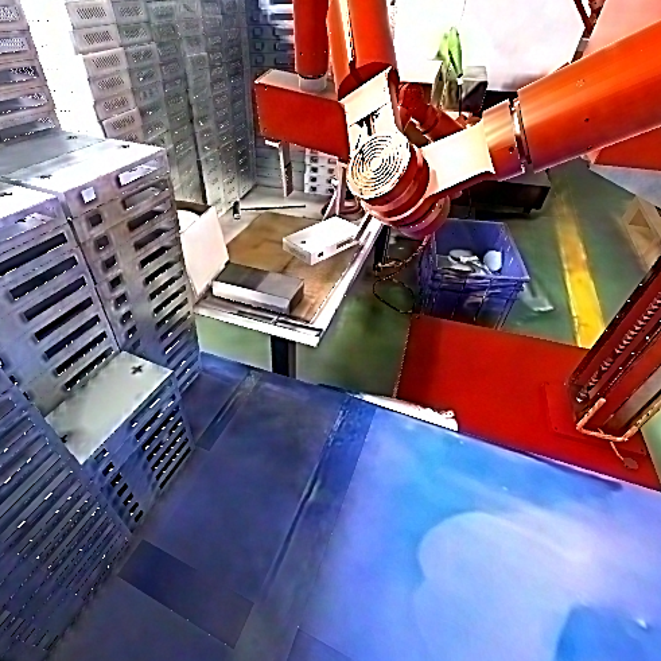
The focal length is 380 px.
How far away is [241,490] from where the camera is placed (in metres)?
0.571

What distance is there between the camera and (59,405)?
1.414 feet

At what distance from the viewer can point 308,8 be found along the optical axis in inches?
17.35

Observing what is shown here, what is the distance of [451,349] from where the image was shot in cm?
114.6

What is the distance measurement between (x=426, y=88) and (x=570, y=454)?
1299 millimetres

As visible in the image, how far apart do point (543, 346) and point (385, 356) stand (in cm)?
51.3

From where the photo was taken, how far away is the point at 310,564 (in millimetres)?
502

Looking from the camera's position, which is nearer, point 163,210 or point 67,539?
point 67,539

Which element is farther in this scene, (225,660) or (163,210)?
(163,210)

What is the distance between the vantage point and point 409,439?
2.210 feet

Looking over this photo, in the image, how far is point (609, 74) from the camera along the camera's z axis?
290 millimetres

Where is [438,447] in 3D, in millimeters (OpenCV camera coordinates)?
(179, 206, 666)

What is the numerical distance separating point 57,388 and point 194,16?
0.783 metres

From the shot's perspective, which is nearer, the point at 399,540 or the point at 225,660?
the point at 225,660

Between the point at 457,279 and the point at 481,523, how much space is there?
108.0 cm

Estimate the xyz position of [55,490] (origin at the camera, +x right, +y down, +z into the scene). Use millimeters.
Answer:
(-278, 163, 343)

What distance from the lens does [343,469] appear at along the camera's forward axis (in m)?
0.617

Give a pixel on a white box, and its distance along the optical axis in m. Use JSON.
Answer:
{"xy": [333, 230], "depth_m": 0.874}
